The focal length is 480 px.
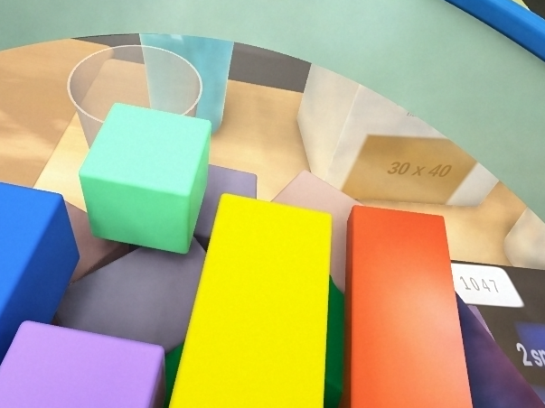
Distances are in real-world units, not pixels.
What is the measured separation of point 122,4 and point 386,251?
0.140m

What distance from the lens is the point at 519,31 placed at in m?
0.164

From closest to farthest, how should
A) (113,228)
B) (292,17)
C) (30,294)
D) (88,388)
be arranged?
(88,388) < (30,294) < (113,228) < (292,17)

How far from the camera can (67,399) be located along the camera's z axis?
0.101m

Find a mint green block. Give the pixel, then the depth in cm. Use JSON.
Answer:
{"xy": [145, 171], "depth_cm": 14.3}

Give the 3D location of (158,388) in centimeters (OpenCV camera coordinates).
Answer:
(-2.7, 4.4, 11.4)

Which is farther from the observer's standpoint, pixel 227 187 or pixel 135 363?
pixel 227 187

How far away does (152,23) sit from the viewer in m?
0.195

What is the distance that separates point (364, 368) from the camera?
0.464ft

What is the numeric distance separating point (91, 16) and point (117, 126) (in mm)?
63

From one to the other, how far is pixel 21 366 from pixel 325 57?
15.7cm

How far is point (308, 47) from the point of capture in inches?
7.90

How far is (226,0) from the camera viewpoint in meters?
0.197

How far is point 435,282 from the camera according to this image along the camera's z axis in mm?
161

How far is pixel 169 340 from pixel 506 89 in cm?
14.3

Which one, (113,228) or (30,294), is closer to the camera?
(30,294)

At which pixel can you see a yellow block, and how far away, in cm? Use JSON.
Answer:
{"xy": [224, 402], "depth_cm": 10.6}

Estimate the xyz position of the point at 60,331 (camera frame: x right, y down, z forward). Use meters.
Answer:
(-0.049, 0.029, 0.109)

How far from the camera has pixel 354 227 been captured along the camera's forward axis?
0.174 meters
